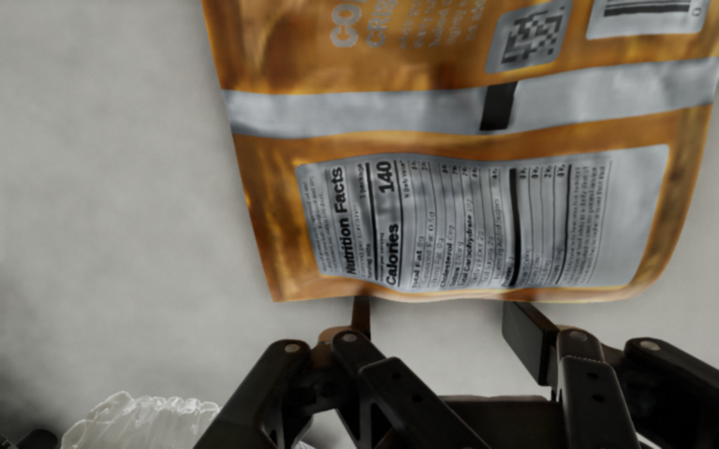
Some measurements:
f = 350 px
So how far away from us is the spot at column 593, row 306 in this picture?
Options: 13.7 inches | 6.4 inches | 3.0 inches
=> 6.4 inches
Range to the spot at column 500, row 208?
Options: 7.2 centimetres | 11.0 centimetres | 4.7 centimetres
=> 11.0 centimetres
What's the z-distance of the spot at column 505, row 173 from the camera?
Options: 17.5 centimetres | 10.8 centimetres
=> 10.8 centimetres
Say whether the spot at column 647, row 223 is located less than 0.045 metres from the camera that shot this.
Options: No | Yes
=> No
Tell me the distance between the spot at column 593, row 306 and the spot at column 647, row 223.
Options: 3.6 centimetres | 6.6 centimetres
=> 6.6 centimetres
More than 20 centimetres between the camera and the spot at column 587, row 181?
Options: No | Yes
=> No
